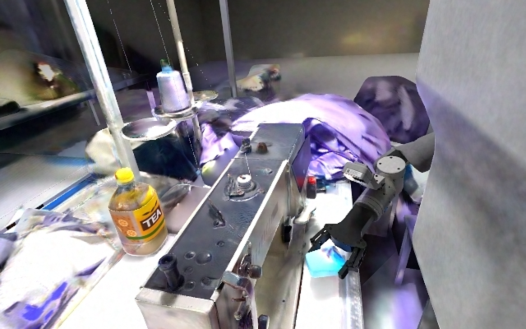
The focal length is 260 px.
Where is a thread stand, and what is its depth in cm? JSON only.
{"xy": [161, 127], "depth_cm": 62.8}
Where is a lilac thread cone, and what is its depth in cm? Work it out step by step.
Location: (167, 92)
Opposite edges: (158, 89), (185, 84)
Size in the image = √((185 - 158)² + (89 - 84)²) = 27 px
True size ≈ 6.8 cm
Distance from the camera = focal length · true size / size in the image = 260 · 6.8 / 27 = 65.5 cm
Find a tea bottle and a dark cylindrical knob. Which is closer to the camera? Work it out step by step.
Tea bottle: at (140, 208), depth ≈ 54.2 cm
Dark cylindrical knob: at (169, 269), depth ≈ 24.8 cm
Compare the depths: 24.8 < 54.2
Answer: dark cylindrical knob
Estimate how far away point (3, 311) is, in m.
0.498
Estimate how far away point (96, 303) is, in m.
0.503
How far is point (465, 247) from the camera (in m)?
0.176
